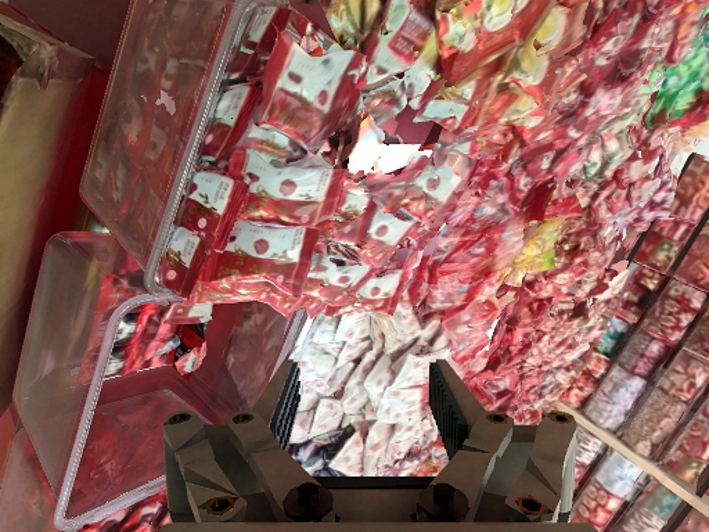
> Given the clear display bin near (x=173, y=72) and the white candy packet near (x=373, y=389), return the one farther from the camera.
white candy packet
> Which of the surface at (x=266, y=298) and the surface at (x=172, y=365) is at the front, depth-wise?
surface at (x=266, y=298)
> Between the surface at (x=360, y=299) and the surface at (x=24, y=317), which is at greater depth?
surface at (x=24, y=317)
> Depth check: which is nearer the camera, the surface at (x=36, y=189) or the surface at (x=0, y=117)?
surface at (x=0, y=117)
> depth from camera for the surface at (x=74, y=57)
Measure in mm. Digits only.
356
